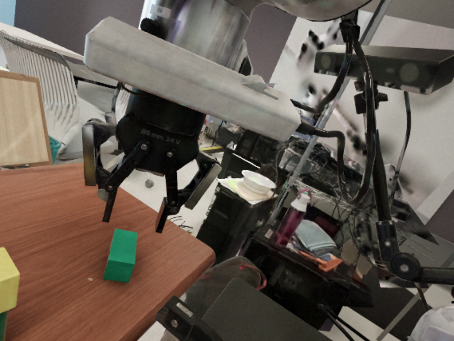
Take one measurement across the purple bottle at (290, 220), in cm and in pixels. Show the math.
True size ≈ 28.2 cm
Opposite edges: (278, 244), (308, 189)
Apparent size = √((308 − 278)² + (244 − 189)²) = 63 px
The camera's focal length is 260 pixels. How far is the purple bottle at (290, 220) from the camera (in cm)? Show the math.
Depth = focal length × true size ÷ apparent size = 260 × 28.2 ÷ 63 = 116.4 cm
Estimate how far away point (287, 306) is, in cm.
117.7
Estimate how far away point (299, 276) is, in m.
1.127
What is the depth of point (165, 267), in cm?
34.6
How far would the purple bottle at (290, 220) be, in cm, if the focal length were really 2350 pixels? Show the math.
Depth = focal length × true size ÷ apparent size = 2350 × 28.2 ÷ 63 = 1051.9 cm
